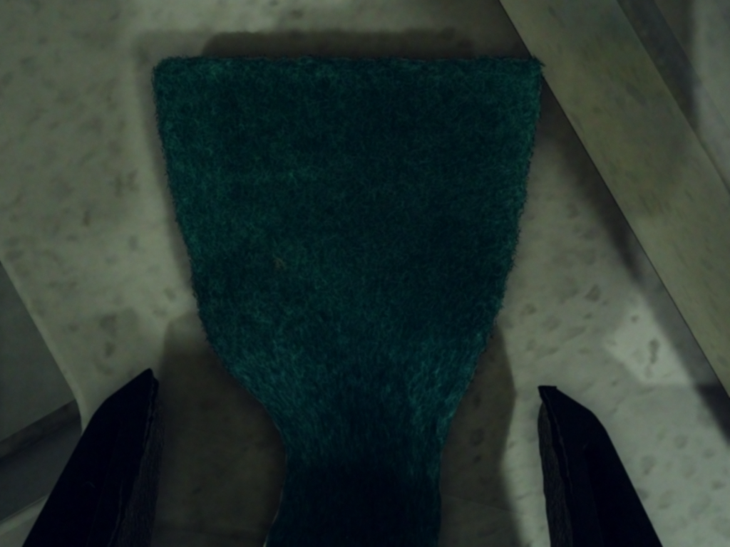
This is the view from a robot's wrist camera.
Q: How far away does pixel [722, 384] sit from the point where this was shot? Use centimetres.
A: 14.6
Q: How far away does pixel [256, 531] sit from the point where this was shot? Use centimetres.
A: 14.7
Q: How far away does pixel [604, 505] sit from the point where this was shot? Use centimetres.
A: 11.6
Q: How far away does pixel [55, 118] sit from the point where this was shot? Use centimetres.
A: 14.9
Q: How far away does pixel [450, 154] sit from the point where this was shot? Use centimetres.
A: 12.4
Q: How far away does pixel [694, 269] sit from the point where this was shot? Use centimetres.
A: 13.0
